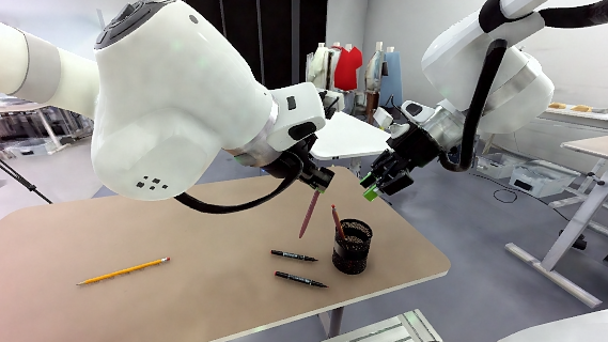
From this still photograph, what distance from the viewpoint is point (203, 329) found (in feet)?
1.301

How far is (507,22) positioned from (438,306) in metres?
1.596

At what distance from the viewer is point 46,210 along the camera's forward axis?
2.298ft

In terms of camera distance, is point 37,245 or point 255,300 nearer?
point 255,300

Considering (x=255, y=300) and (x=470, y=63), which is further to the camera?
(x=255, y=300)

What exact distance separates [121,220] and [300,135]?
0.716 meters

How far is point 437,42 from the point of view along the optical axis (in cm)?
34.4

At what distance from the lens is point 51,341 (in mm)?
369

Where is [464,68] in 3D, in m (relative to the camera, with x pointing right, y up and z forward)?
(0.222, 0.141, 0.326)

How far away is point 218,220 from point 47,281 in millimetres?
383

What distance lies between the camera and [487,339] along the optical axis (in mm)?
1212

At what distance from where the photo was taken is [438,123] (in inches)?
16.91

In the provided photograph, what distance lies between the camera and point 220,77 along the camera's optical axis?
7.34 inches

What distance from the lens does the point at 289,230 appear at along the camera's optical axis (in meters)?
0.643

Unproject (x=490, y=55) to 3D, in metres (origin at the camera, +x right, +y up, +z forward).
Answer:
(0.219, 0.136, 0.278)

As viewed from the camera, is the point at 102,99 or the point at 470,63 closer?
the point at 102,99

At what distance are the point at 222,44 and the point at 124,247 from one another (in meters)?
0.636
